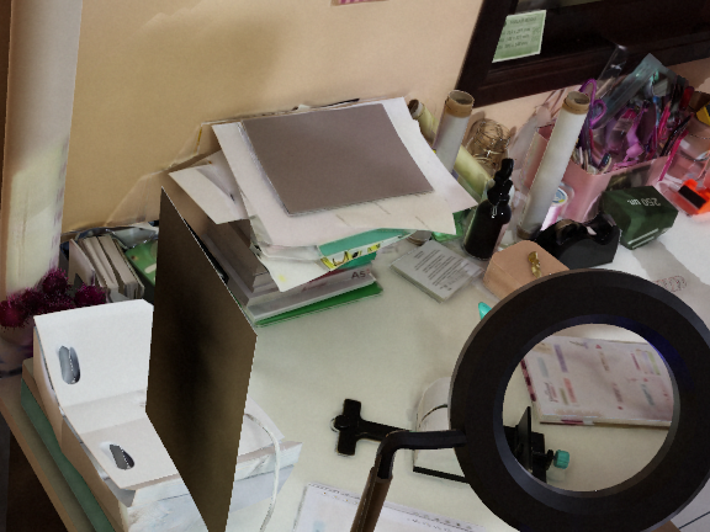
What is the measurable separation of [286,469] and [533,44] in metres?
0.914

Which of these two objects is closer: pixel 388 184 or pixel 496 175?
pixel 388 184

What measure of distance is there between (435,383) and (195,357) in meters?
0.629

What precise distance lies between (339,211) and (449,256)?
13.09 inches

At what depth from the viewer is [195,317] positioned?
2.819 feet

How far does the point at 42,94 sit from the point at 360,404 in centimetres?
55.7

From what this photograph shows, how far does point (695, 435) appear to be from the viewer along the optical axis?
755 mm

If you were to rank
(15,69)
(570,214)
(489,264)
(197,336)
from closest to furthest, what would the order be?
(197,336)
(15,69)
(489,264)
(570,214)

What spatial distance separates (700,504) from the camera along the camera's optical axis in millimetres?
2530

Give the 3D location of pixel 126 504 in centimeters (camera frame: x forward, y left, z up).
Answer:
(108.9, 21.2, -22.1)

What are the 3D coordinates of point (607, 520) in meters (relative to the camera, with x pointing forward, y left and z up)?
(0.760, -0.163, -0.164)

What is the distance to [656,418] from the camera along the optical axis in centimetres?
157.8

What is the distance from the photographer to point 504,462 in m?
0.752

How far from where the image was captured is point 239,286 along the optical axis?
1.576 m

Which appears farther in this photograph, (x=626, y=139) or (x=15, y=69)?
(x=626, y=139)

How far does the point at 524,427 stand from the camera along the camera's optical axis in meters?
1.472

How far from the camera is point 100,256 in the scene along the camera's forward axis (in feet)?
4.743

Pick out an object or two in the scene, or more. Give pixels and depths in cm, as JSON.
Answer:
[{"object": "brown cardboard sheet", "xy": [312, 144], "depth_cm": 153.9}]
